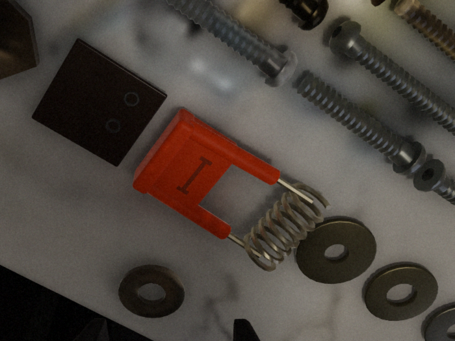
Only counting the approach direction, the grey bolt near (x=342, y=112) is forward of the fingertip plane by 1.9 cm.
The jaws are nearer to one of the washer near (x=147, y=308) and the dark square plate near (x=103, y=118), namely the washer.
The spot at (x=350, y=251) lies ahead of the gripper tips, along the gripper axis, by 2.2 cm.
